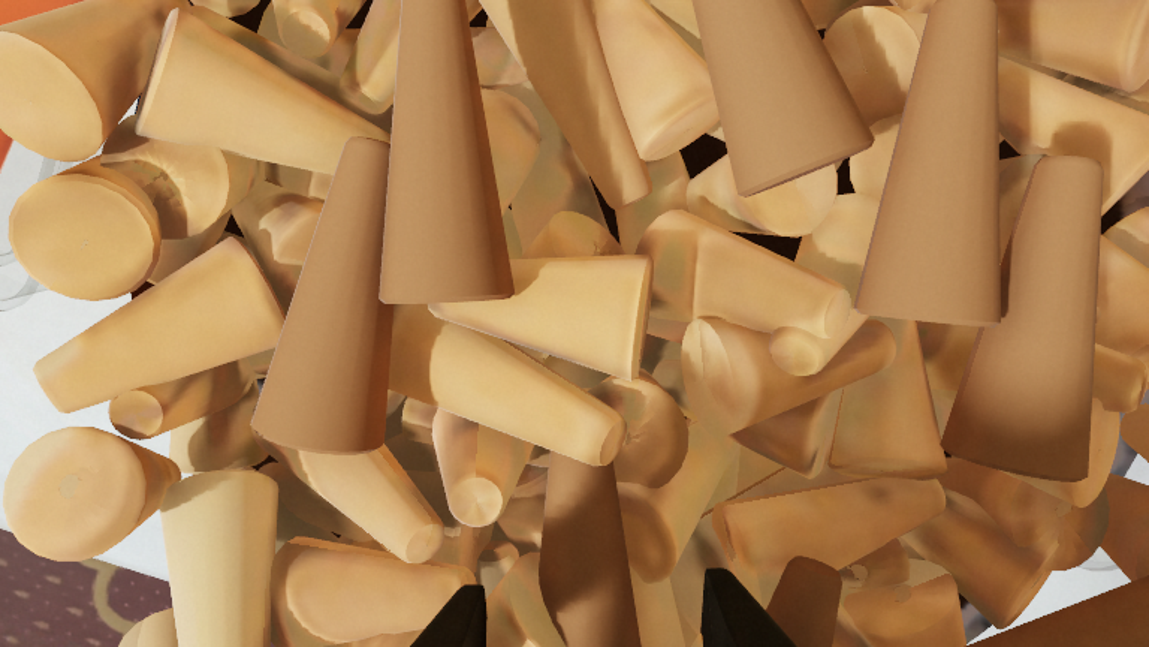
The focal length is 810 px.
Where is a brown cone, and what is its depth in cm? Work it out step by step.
Position in the image: (575, 521)
Endpoints: (540, 557), (625, 544)
Apparent size = sqrt((625 - 540)^2 + (557 - 544)^2) = 86 px
Physical size ≈ 1.2 cm
Distance from the camera = focal length * physical size / apparent size = 810 * 1.2 / 86 = 11.3 cm
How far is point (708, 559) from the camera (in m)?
0.13
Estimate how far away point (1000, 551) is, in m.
0.12
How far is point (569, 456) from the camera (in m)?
0.11
